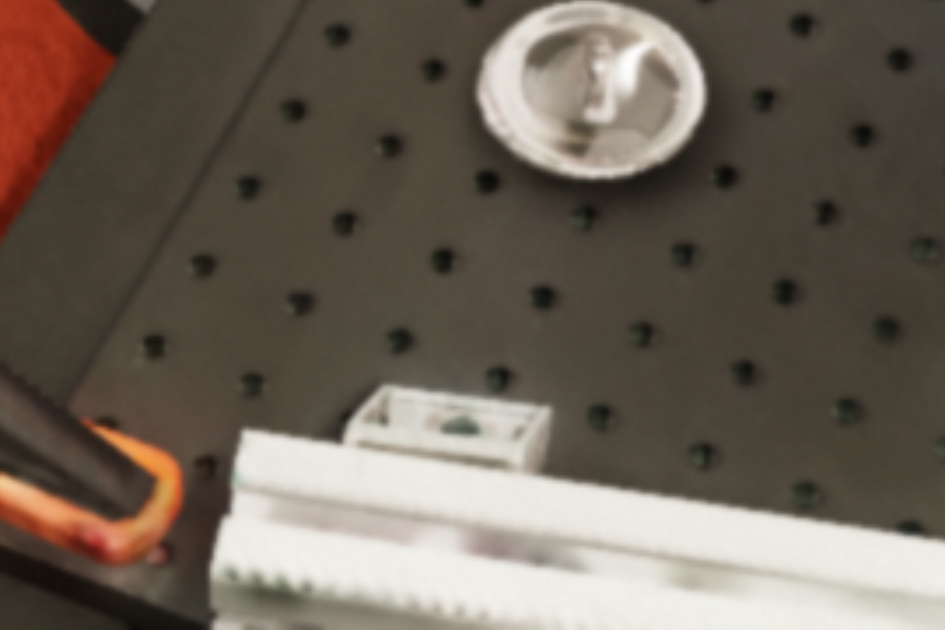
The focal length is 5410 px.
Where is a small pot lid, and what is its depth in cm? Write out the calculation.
Location: (593, 57)
Endpoints: (476, 91), (703, 91)
Size in the image = 703 - 476 = 227 px
Actual size: about 5.4 cm
Depth = focal length * actual size / size in the image = 5410 * 5.4 / 227 = 128.7 cm
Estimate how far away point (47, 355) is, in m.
1.265
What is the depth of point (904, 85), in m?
1.305
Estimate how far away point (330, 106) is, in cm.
129.7
